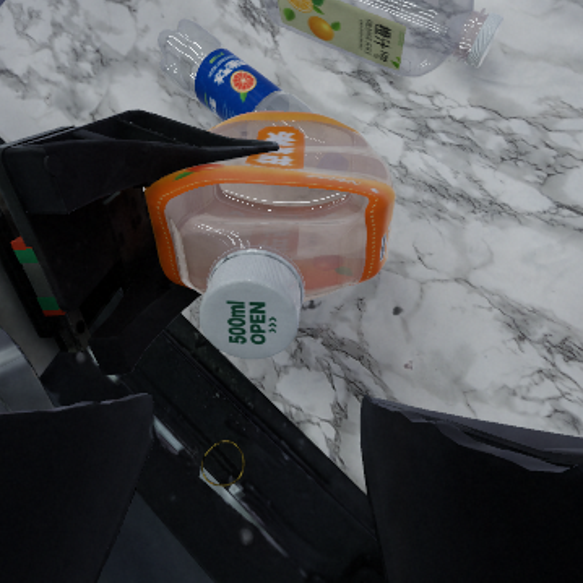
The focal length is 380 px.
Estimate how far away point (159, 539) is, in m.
0.350
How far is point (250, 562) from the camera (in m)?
0.330
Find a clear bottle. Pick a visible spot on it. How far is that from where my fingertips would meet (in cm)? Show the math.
Where the fingertips would meet: pixel (252, 390), depth ≈ 8.9 cm
Clear bottle: pixel (343, 223), depth ≈ 13.8 cm
Forward = object depth − fingertip depth = 13.8 − 8.9 = 4.9 cm
Right of the fingertips ≈ 2.7 cm
Down from the fingertips ≈ -4.8 cm
Total distance = √(forward² + right² + down²) = √(4.9² + 2.7² + (-4.8)²) = 7.4 cm
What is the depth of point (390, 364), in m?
0.339
